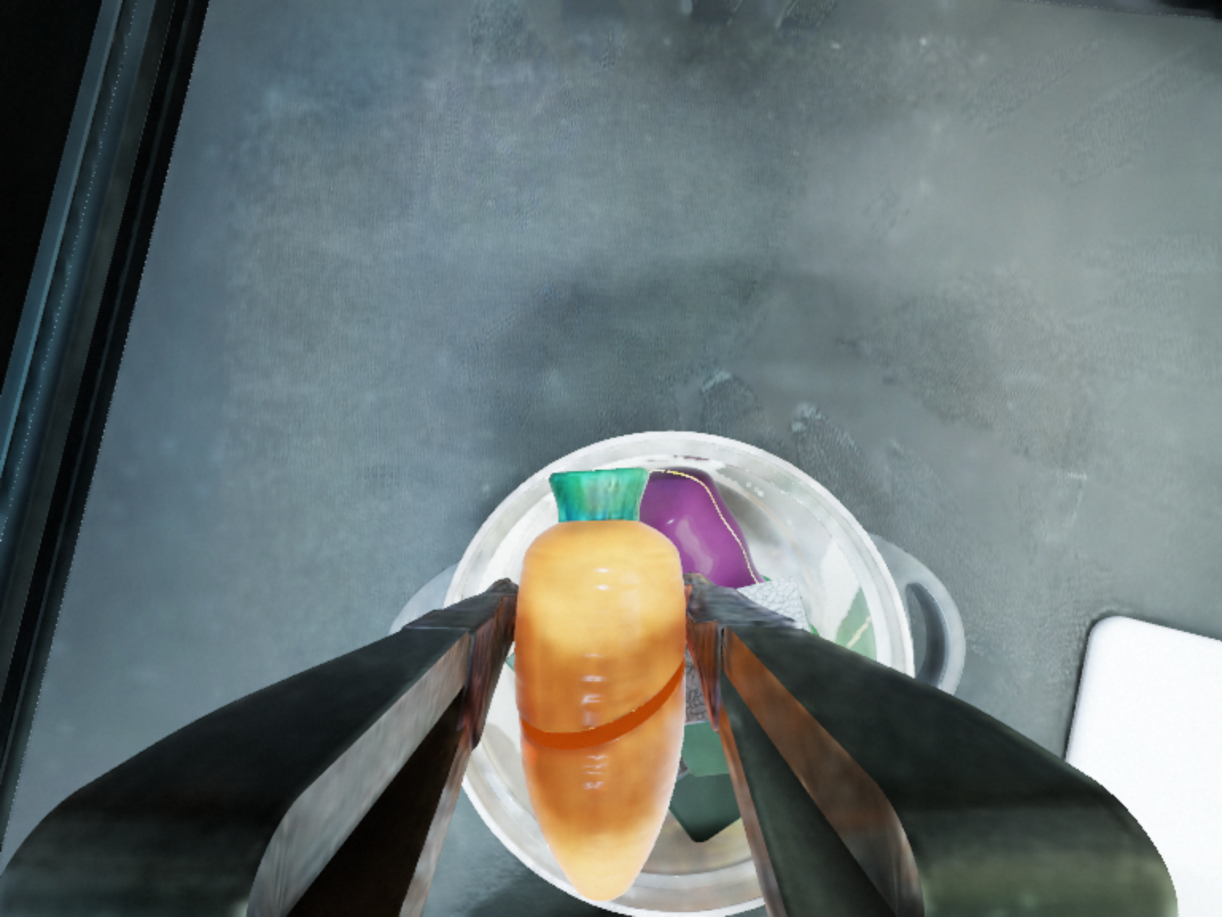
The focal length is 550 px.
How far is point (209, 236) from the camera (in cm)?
20.6
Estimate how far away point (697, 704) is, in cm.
12.4
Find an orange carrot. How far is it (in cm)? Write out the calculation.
Location: (589, 642)
Edge pixels: (599, 470), (599, 727)
Apparent size = 727 - 470 = 257 px
True size ~ 4.5 cm
Distance from the camera = focal length * true size / apparent size = 550 * 4.5 / 257 = 9.6 cm
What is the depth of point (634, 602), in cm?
9.6
